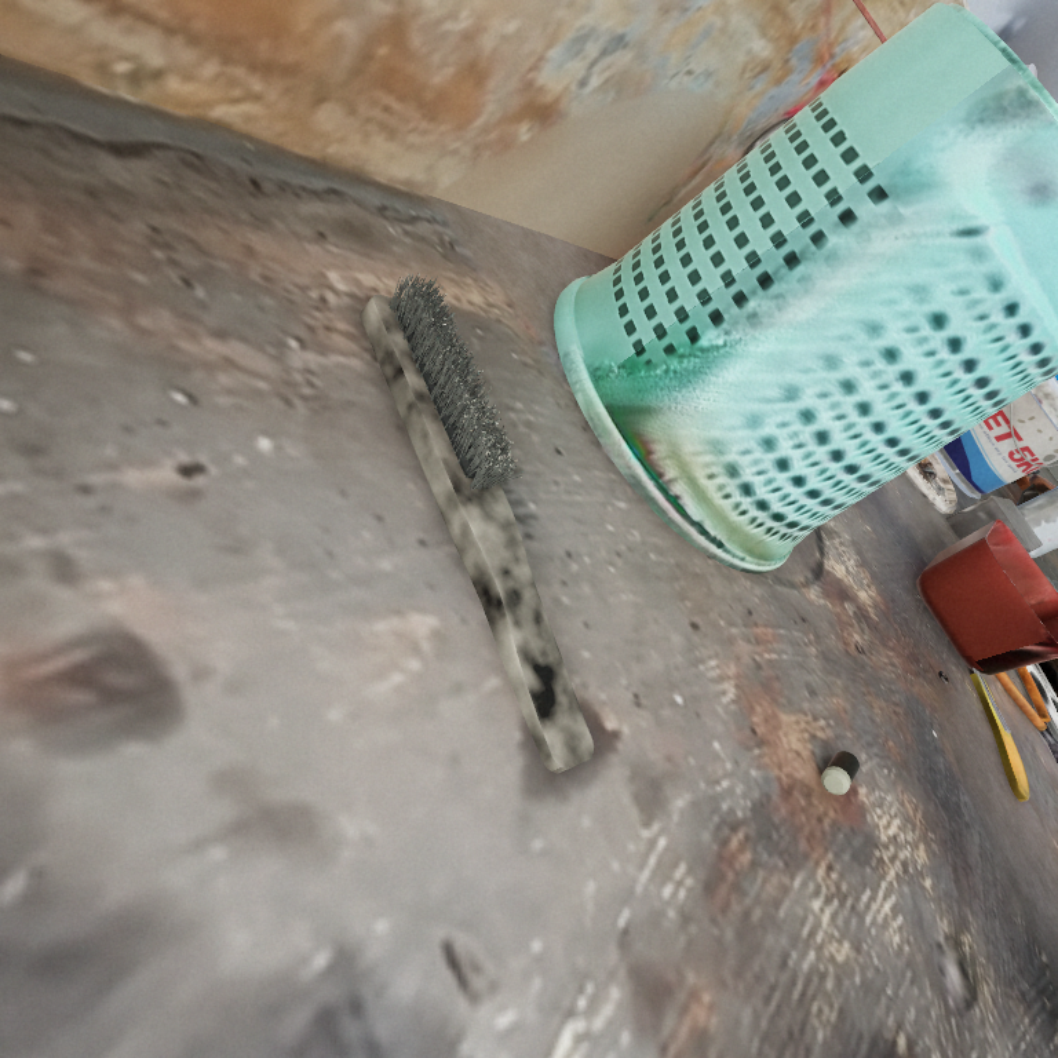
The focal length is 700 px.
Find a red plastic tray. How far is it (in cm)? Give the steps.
Pixel: (1017, 627)
Edges: (954, 543), (1034, 663)
Span in the image = sqrt((1034 - 954)^2 + (663 - 543)^2) = 144 px
Physical span: about 14.0 cm
Distance from the camera = focal length * physical span / span in the image = 700 * 14.0 / 144 = 68.1 cm
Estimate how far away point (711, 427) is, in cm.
39.1
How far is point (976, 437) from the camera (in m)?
1.144
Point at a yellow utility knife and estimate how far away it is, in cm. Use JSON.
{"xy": [1009, 752], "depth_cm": 60.6}
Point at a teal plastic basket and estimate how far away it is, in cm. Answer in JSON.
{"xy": [925, 232], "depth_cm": 32.2}
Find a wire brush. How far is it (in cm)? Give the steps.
Pixel: (452, 416)
Edges: (397, 283), (592, 757)
Span in the image = sqrt((592 - 397)^2 + (757 - 283)^2) = 513 px
Physical span: about 21.6 cm
Distance from the camera = focal length * physical span / span in the image = 700 * 21.6 / 513 = 29.5 cm
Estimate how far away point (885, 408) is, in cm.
36.6
